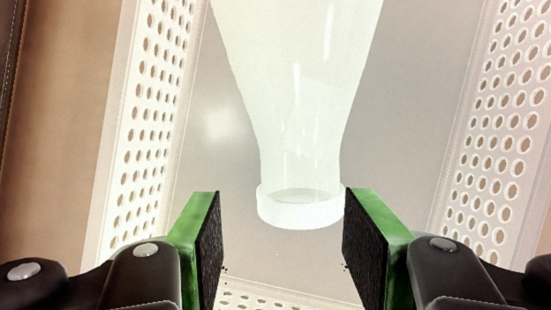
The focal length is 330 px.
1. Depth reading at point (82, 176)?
Somewhere near 9.5 inches.
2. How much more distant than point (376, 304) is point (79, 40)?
Roughly 6.3 inches farther from the camera.
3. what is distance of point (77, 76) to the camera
Close to 9.3 inches.
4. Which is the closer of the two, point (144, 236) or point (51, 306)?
Point (51, 306) is nearer.
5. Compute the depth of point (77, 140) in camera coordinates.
It's about 9.4 inches away.
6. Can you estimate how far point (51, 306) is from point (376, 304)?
Somewhere around 2.5 inches.
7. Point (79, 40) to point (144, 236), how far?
The distance is about 5.7 inches.
